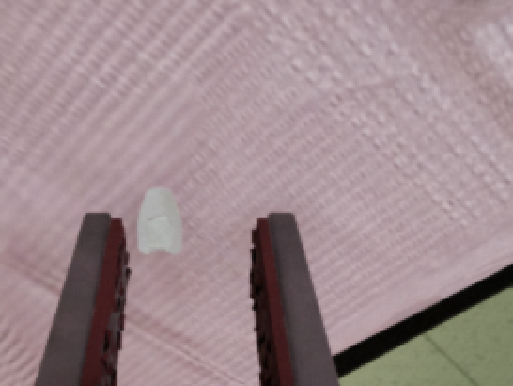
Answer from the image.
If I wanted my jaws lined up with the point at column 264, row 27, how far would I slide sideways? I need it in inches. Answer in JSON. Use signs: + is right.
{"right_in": 0.6}
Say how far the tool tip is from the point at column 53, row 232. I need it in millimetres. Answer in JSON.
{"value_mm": 42}
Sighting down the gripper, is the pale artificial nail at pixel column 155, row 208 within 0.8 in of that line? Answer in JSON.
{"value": true}
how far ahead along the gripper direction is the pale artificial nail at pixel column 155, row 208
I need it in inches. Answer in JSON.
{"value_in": 0.7}
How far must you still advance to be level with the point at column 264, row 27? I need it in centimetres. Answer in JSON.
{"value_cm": 2.1}
